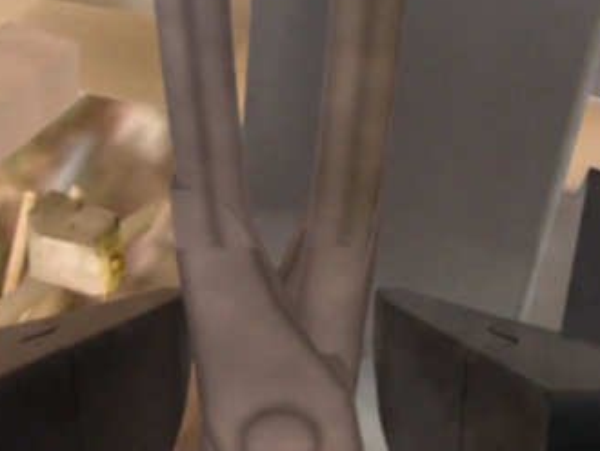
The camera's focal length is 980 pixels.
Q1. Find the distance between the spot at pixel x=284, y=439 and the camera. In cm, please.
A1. Around 13.6 centimeters

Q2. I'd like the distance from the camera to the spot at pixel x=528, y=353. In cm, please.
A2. Around 8.5 centimeters

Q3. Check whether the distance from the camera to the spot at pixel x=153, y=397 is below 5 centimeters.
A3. No

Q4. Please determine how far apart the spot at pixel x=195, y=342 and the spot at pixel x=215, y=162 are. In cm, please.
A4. Around 2.6 centimeters

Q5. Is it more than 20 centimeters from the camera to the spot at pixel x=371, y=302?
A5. Yes

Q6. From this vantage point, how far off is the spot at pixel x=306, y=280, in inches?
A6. Around 5.2 inches

